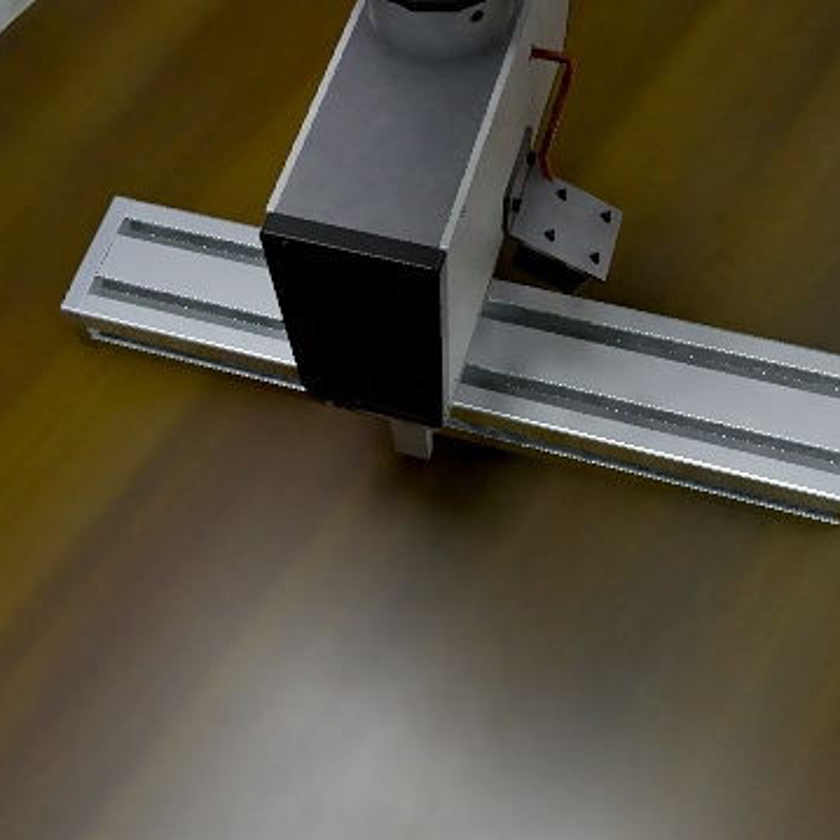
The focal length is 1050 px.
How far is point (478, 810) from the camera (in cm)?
35.9
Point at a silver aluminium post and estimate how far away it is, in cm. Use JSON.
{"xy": [742, 434], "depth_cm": 38.6}
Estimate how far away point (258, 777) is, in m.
0.37
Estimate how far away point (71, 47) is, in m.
0.53
